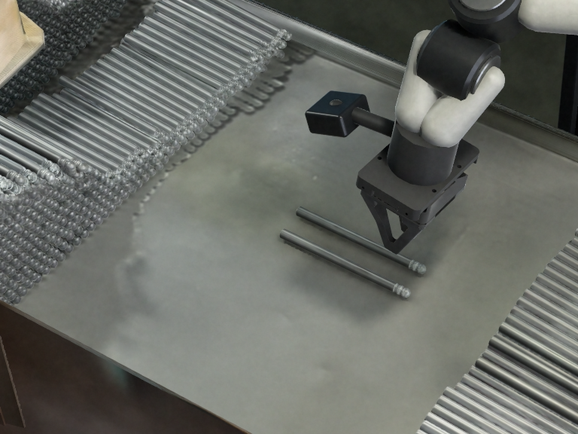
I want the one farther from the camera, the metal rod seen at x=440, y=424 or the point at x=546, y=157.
point at x=546, y=157

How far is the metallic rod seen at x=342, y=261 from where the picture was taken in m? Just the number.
1.78

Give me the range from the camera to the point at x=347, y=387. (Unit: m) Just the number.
1.69

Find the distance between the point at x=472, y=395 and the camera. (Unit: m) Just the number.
1.56

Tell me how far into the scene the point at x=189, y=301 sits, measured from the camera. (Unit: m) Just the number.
1.77

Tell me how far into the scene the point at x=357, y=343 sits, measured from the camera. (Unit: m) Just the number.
1.73

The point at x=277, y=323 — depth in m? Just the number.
1.75

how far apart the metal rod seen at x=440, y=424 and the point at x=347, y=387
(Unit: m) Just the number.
0.19

